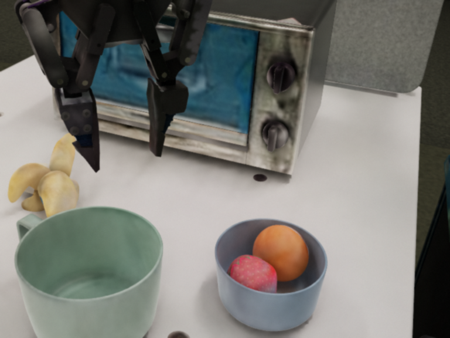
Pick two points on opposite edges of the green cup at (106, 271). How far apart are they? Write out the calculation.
Real size ≈ 12.5 cm
Edge pixels: (16, 271), (161, 271)
Size in the image = 161 − 16 = 145 px
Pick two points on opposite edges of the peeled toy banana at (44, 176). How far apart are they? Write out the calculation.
Real size ≈ 7.3 cm
Edge pixels: (10, 179), (70, 174)
Size in the image = √((70 − 10)² + (179 − 174)²) = 60 px
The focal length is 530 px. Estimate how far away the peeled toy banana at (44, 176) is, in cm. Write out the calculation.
Depth = focal length × real size / size in the image = 530 × 7.3 / 60 = 64.5 cm
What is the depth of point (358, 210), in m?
0.685
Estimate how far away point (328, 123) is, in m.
0.897
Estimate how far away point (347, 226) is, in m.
0.654
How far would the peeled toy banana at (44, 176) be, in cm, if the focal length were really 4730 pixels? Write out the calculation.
Depth = focal length × real size / size in the image = 4730 × 7.3 / 60 = 575.5 cm
